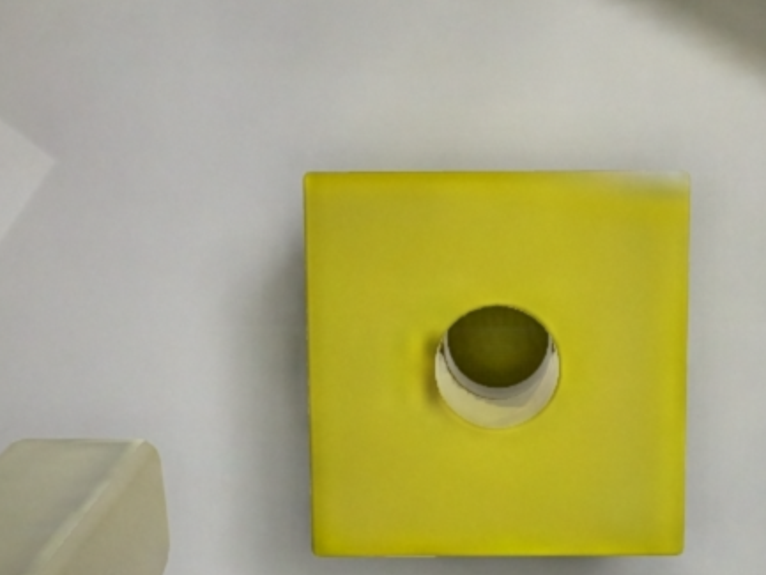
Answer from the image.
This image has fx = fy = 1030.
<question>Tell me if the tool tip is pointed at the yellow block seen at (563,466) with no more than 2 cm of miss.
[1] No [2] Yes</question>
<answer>[2] Yes</answer>
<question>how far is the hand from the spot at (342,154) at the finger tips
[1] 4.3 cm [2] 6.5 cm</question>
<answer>[2] 6.5 cm</answer>
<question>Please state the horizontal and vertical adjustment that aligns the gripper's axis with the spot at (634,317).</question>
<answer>Right: 1.8 cm, then up: 1.7 cm</answer>
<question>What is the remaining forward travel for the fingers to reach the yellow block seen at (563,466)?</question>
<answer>1.2 cm</answer>
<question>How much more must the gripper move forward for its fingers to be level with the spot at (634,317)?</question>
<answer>1.6 cm</answer>
